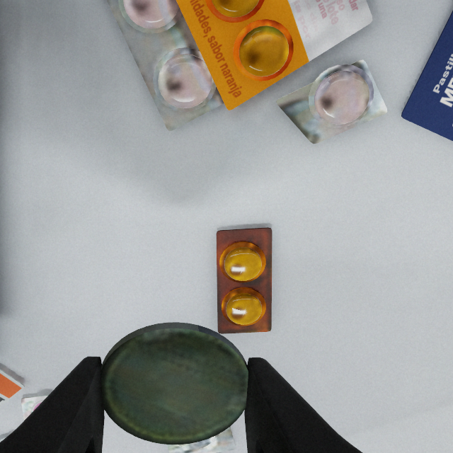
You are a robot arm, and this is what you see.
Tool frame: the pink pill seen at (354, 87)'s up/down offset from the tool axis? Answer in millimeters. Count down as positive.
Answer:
-46
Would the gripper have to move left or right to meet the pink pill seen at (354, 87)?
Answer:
right
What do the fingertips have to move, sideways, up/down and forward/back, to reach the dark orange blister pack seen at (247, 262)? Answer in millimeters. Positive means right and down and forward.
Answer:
(19, -2, 43)
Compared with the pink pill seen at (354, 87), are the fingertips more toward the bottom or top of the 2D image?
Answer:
bottom
